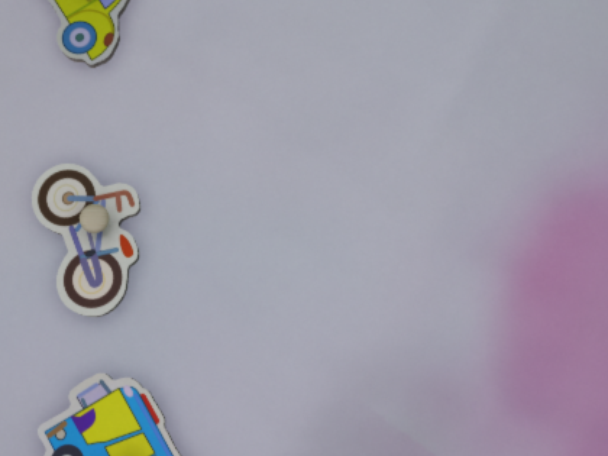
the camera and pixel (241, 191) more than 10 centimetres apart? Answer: yep
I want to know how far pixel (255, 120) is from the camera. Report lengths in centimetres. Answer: 35.7 centimetres
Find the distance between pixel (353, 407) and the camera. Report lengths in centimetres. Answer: 32.7 centimetres
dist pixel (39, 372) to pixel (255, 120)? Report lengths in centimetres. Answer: 14.7 centimetres
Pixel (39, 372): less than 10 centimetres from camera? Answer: nope
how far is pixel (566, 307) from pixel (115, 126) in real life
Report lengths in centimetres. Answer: 21.7 centimetres
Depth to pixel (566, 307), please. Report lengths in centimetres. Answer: 33.9 centimetres
